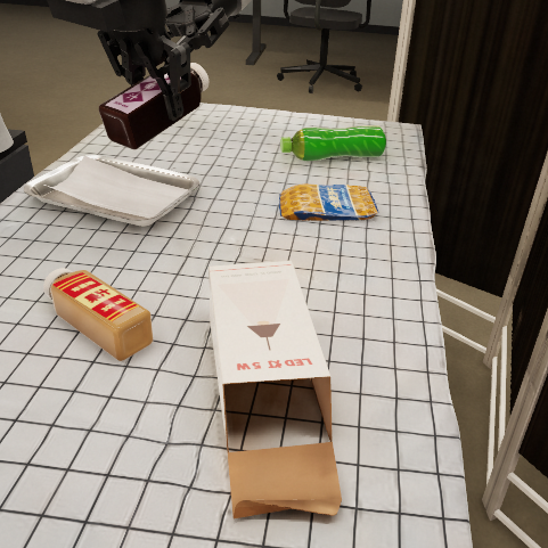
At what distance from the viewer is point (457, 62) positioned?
1.48 metres

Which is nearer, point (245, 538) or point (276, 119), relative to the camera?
point (245, 538)

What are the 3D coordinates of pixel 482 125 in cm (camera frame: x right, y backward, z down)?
(54.4, -149.3, -38.6)

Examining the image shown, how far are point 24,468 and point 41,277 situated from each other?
32.4 centimetres

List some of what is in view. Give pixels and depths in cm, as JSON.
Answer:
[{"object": "metal tray", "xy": [67, 201], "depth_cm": 100.0}, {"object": "dark purple juice bottle", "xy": [136, 104], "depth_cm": 72.3}, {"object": "white sheet", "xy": [116, 188], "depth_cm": 103.6}, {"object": "white lamp box", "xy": [264, 332], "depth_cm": 59.8}, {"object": "green drink bottle", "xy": [368, 140], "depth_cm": 117.1}, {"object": "light brown drink bottle", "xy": [89, 312], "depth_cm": 67.7}]

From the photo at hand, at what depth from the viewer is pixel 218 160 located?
1.17 m

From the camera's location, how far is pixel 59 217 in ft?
3.14

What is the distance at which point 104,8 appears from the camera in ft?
1.99

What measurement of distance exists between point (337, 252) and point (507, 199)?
83.5 centimetres

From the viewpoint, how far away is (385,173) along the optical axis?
1.15 metres

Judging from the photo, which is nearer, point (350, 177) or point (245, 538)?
point (245, 538)

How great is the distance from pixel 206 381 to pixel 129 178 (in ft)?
1.75

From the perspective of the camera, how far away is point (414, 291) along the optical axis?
0.81 m

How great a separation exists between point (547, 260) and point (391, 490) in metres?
0.87

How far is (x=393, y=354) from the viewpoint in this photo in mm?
697

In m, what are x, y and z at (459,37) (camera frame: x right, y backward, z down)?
(0.470, -1.447, -0.600)

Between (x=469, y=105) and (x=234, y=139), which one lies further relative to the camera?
(x=469, y=105)

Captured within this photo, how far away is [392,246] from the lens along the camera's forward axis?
90.9cm
